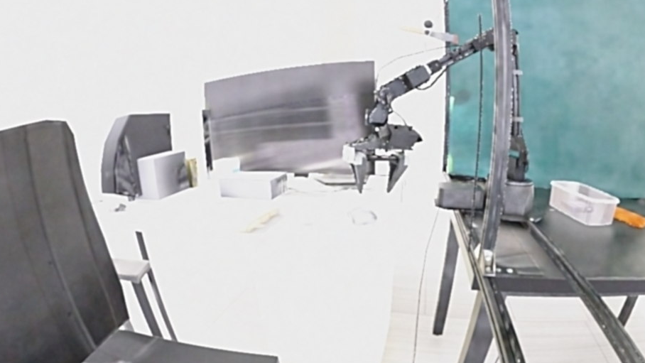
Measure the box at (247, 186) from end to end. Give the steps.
Real span ≈ 23.1 cm
Edges: (218, 186), (288, 186)
Span in pixels = 288 - 218 = 70 px
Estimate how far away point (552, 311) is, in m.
1.347
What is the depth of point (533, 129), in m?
0.945
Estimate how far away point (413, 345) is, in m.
1.236
